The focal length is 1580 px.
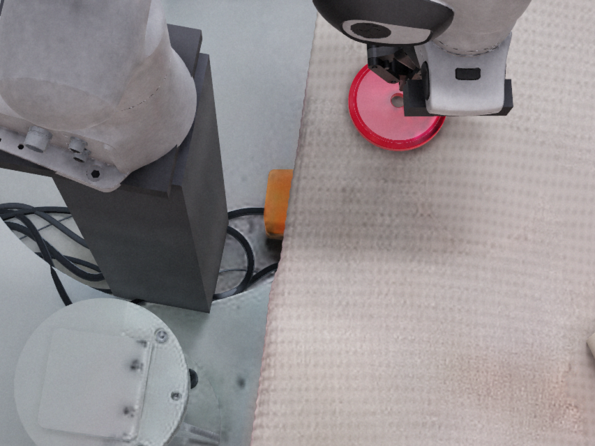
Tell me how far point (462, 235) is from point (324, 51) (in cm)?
23.4

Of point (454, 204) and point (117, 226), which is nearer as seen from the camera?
point (454, 204)

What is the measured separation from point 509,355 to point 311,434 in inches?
8.12

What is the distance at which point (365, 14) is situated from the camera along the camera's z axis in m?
1.219

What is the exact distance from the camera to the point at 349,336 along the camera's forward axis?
5.020ft

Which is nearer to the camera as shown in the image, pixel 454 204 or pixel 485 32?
pixel 485 32

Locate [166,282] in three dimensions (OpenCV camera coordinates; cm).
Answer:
(-17.3, 7.9, 208.8)

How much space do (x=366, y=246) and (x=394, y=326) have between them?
0.084m

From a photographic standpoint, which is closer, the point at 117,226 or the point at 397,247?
the point at 397,247

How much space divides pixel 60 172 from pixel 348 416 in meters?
0.365

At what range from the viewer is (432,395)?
1.518 meters

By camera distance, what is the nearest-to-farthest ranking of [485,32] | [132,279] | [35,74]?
[35,74] < [485,32] < [132,279]

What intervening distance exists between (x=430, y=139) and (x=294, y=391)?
0.286m

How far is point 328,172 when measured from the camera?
1568 mm

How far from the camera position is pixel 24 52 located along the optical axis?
1.175m

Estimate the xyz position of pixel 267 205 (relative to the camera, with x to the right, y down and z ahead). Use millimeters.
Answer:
(-43, -24, 2258)

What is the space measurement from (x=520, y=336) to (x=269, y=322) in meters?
0.244

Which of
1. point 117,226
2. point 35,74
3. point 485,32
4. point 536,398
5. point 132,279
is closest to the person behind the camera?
point 35,74

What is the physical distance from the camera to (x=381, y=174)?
1.568m

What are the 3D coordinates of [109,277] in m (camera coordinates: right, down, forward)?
(-0.252, 0.073, 2.126)

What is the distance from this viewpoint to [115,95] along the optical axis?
1203 mm

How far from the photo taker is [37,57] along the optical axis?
1171 mm

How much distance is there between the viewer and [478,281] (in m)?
1.545
